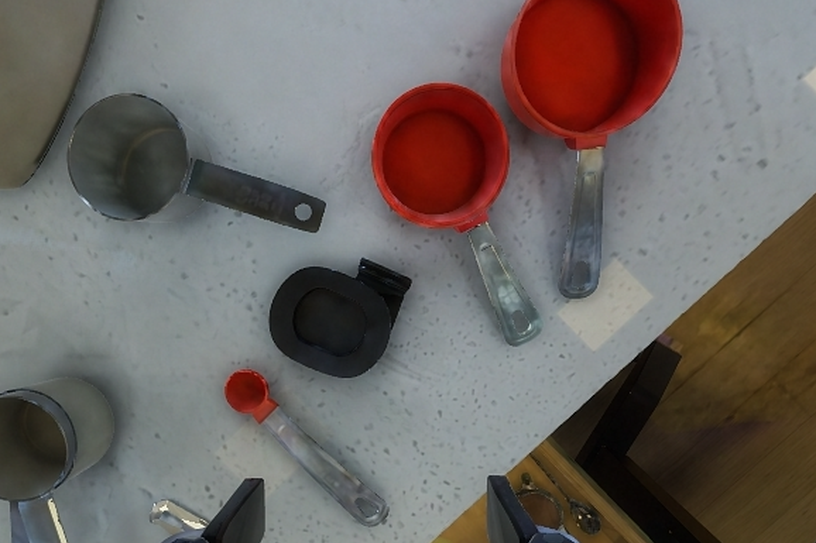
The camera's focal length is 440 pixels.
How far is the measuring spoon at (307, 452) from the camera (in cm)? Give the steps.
Actual size ≈ 11.5 cm
Endpoints: (230, 375), (379, 523)
Size in the image = sqrt((379 - 230)^2 + (523 - 375)^2) = 210 px
Depth = focal length * actual size / size in the image = 440 * 11.5 / 210 = 24.1 cm
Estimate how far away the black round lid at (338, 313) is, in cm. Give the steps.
Actual size ≈ 6.3 cm
Endpoints: (278, 289), (390, 334)
Size in the image = sqrt((390 - 278)^2 + (334 - 289)^2) = 121 px
Depth = focal length * actual size / size in the image = 440 * 6.3 / 121 = 22.9 cm
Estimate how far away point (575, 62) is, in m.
0.223
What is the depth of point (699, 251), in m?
0.232
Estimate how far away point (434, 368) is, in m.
0.242
